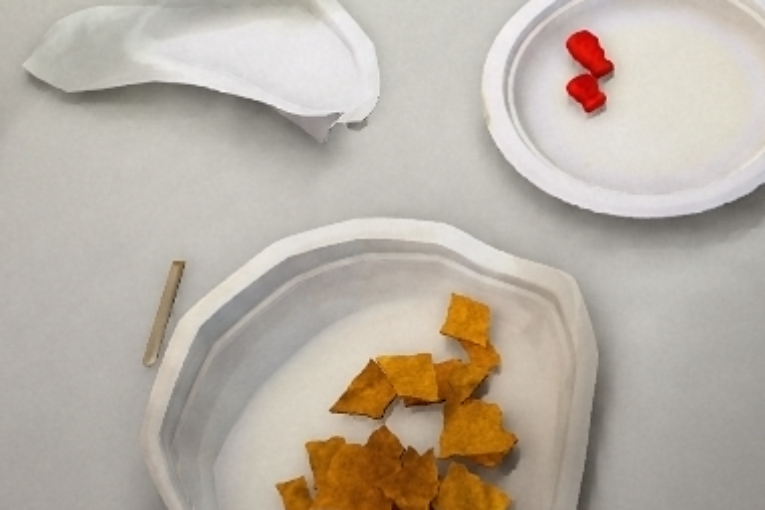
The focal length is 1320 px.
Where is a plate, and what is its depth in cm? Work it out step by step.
Location: (264, 332)
Edge pixels: (155, 382), (596, 382)
Span in pixels = 596 - 155 = 441 px
Actual span ≈ 16.4 cm
Distance = focal length · actual span / span in pixels = 1320 · 16.4 / 441 = 49.1 cm
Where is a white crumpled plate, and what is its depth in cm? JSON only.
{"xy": [251, 15], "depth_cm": 66.4}
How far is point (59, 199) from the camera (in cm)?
60.0
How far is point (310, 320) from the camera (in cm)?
53.4
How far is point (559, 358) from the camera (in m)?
0.51
